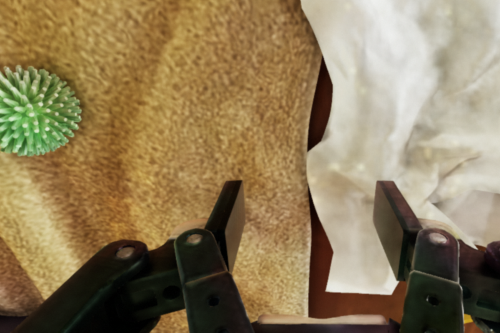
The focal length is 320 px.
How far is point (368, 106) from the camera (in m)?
0.138
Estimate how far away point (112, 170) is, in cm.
17.2
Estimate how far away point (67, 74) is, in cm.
14.9
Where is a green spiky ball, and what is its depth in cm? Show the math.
Location: (15, 103)
Edge pixels: (28, 66), (28, 156)
Apparent span = 156 − 66 = 90 px
True span ≈ 4.0 cm
Distance = focal length × true span ÷ apparent span = 320 × 4.0 ÷ 90 = 14.2 cm
